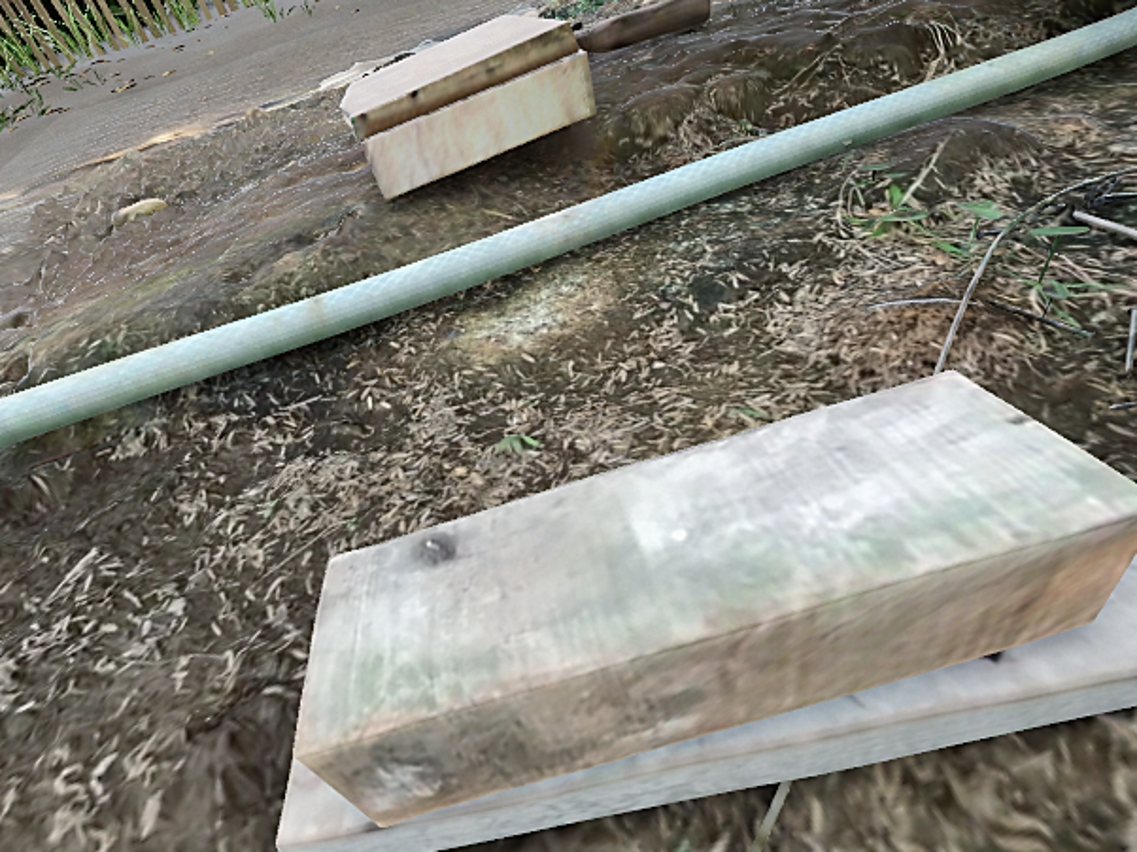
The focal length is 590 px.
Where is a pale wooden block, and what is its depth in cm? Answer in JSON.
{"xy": [930, 582], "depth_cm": 12.2}
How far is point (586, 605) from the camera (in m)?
0.137
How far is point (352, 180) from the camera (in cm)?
50.5
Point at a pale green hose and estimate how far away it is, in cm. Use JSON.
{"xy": [743, 167], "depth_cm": 38.0}
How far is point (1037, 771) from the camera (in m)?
0.147
